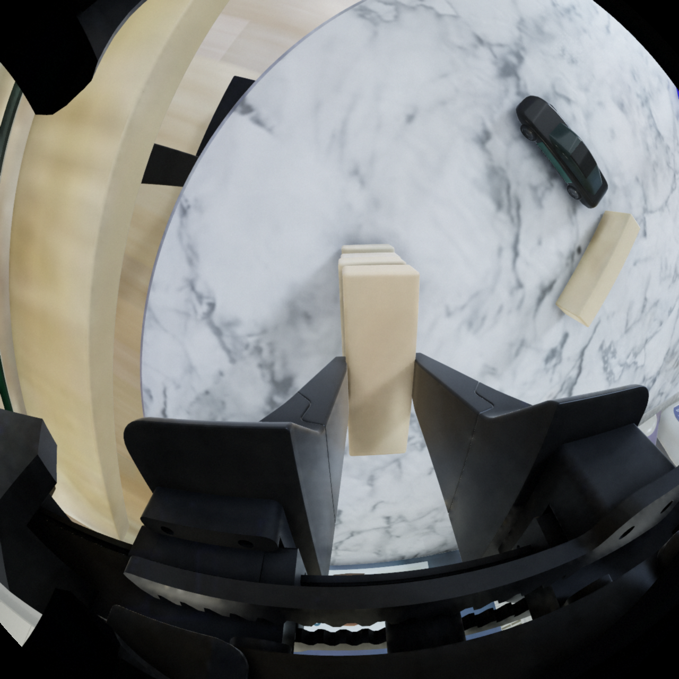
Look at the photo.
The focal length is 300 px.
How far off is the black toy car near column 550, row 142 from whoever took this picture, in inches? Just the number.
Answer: 4.3
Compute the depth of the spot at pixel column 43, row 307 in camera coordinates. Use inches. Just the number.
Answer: 3.9
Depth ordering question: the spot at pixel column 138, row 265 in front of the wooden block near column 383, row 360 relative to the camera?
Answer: no
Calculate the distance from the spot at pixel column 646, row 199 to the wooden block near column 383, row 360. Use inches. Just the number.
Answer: 9.2
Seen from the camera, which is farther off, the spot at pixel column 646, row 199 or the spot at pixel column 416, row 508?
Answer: spot at pixel column 416, row 508
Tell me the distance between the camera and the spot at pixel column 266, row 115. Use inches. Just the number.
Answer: 4.7
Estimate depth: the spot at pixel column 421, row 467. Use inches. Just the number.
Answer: 8.2
